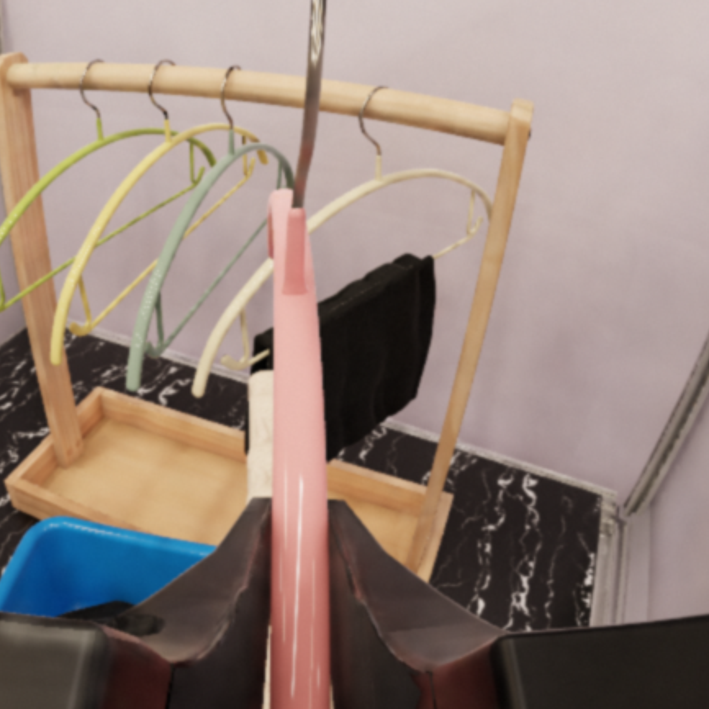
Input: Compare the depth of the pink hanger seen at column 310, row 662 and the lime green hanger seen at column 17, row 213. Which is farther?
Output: The lime green hanger.
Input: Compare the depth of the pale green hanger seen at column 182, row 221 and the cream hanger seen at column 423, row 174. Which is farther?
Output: The cream hanger.
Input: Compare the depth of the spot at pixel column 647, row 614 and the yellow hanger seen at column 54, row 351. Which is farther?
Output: The spot at pixel column 647, row 614.
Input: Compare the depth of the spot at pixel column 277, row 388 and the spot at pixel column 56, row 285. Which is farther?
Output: The spot at pixel column 56, row 285.
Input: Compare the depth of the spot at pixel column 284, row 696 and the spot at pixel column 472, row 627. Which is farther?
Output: The spot at pixel column 284, row 696.
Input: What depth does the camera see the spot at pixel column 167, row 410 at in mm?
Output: ~933 millimeters.
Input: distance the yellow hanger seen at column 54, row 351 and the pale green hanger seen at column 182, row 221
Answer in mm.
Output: ~154 millimeters.
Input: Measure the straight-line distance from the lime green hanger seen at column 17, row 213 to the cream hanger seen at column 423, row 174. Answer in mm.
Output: ~373 millimeters.
